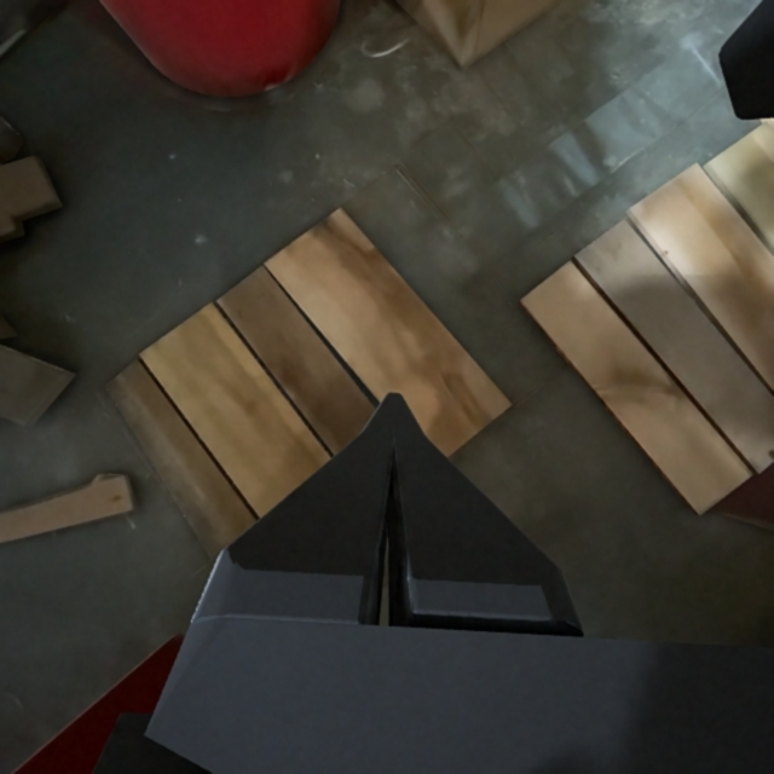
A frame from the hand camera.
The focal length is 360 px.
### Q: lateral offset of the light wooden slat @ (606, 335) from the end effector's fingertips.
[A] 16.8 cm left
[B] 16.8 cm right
B

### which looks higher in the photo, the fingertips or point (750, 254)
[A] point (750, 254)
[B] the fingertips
A

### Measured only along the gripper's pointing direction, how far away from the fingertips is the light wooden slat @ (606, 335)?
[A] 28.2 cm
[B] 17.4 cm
B

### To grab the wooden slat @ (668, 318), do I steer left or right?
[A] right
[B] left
A

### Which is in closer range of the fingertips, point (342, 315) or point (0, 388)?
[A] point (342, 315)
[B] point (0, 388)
A

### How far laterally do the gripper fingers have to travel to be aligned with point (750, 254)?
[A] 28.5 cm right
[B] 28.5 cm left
A

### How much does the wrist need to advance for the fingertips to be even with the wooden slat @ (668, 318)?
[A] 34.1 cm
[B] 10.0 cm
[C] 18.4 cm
C

